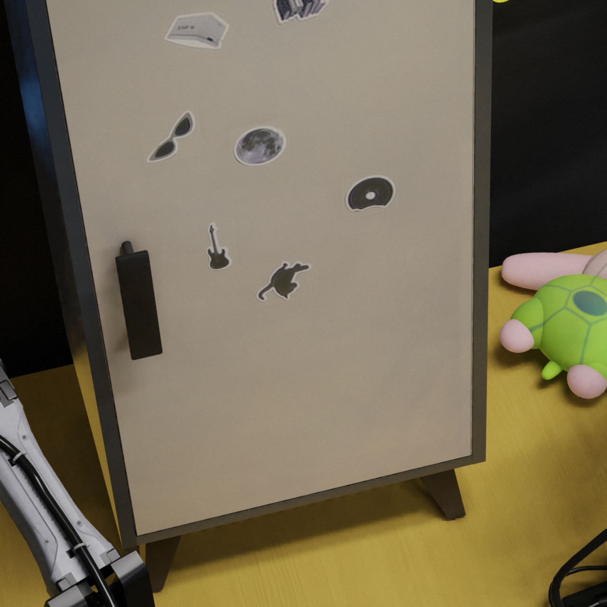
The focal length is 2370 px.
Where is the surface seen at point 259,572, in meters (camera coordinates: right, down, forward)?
(-0.049, 0.296, 2.610)

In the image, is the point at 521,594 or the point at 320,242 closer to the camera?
the point at 320,242

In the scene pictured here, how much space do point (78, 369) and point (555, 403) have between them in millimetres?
569

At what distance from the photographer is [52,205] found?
7.454 feet

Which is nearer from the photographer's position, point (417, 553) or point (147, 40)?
point (147, 40)

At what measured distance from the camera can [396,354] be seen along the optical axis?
2.373m

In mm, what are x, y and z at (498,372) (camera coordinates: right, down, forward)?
(229, 81, 2784)

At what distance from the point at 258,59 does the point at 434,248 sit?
328 millimetres

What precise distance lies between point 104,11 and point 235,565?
0.854 m

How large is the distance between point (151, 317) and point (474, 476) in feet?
2.057

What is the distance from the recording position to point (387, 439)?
2.472 meters

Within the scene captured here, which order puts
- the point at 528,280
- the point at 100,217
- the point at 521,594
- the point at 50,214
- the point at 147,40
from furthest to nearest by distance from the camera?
the point at 528,280, the point at 521,594, the point at 50,214, the point at 100,217, the point at 147,40

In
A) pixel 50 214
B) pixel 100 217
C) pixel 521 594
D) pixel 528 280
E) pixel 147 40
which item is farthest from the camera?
pixel 528 280

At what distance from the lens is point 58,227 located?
2.258 metres

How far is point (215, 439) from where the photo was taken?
2.397 meters

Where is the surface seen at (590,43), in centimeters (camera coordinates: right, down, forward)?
(35.8, -32.4, 295.6)

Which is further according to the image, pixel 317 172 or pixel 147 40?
pixel 317 172

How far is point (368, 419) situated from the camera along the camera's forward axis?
2.439 meters

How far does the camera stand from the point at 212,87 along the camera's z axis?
204.6 cm

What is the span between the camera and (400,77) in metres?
2.096

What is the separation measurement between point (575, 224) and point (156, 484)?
1.132 meters

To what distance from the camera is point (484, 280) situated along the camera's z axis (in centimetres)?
232.7

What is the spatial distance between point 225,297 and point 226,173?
0.535 feet
